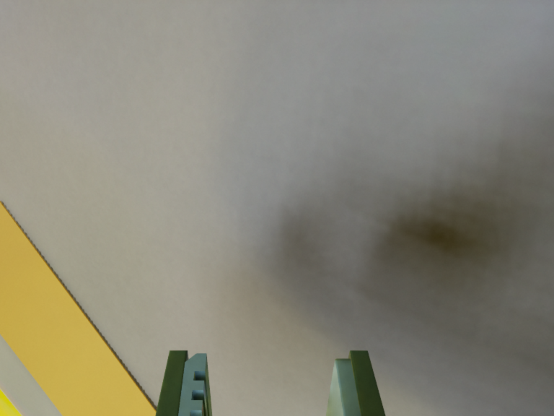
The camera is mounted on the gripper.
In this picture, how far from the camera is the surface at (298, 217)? The distance between the lens and the surface at (298, 217) is 174 millimetres.
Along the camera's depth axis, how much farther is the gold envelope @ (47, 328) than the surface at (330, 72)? The gold envelope @ (47, 328) sits deeper in the scene than the surface at (330, 72), by 153 millimetres.
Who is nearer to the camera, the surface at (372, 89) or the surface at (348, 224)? Measured from the camera, the closer of the surface at (372, 89) and the surface at (348, 224) is the surface at (372, 89).
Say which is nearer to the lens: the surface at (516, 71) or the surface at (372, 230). Comparing how far the surface at (516, 71) and the surface at (372, 230) are from the camera, the nearer is the surface at (516, 71).
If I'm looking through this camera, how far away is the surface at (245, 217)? The camera sees the surface at (245, 217) at a depth of 186 millimetres.
